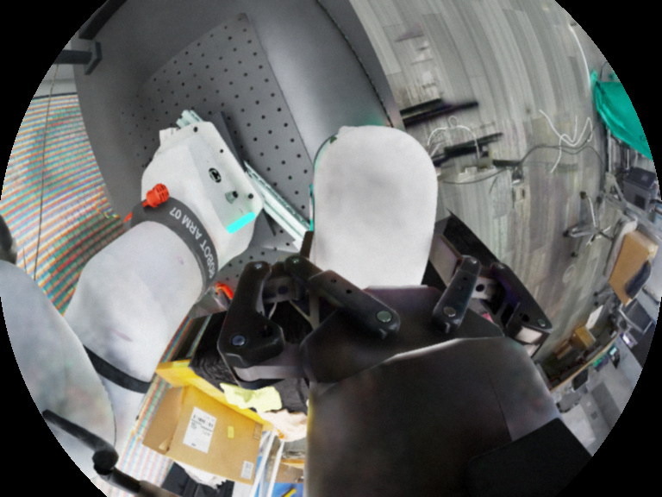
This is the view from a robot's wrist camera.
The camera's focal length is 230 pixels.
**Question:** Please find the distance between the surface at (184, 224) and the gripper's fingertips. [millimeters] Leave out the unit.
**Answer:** 182

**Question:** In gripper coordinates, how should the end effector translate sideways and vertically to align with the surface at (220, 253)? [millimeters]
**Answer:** 164 left and 50 down

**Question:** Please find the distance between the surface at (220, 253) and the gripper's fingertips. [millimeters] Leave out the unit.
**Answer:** 181

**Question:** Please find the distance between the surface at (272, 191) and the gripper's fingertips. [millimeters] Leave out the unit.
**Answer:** 214

